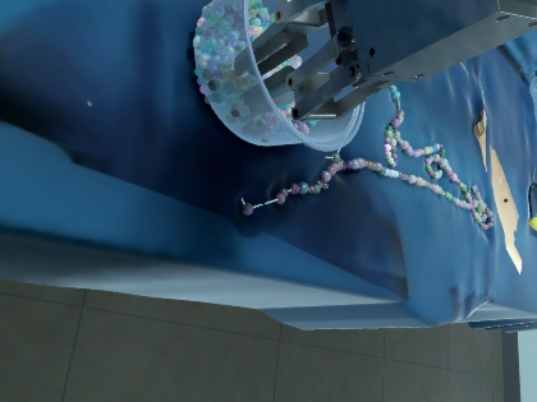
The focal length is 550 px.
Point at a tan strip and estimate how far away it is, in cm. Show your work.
Position in the image: (512, 218)
Opposite edges: (490, 144), (521, 268)
Apparent span = √((521 - 490)² + (268 - 144)²) = 128 px
True span ≈ 23.5 cm
Depth = focal length · true span / apparent span = 550 · 23.5 / 128 = 101.0 cm
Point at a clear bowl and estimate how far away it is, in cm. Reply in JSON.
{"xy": [243, 82], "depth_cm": 34.6}
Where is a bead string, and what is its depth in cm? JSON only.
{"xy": [390, 146], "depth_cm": 61.1}
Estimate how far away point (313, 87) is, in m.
0.328
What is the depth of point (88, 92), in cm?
30.1
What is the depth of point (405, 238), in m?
0.612
